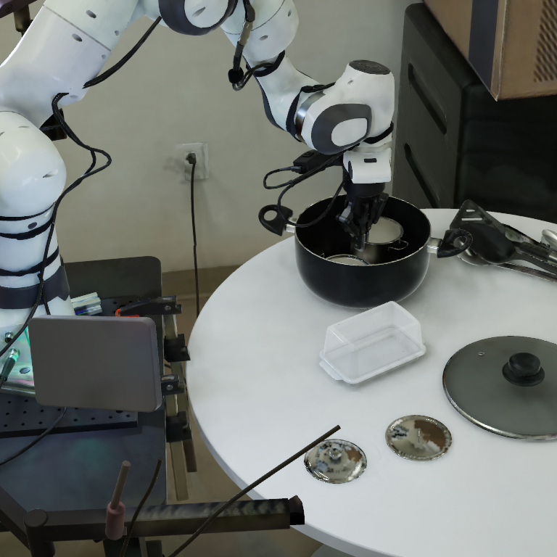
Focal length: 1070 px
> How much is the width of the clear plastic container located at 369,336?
0.10 m
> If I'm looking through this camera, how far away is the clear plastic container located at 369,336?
1.70 m
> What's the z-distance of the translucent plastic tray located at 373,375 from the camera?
1.71 m
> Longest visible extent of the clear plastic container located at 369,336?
0.16 m
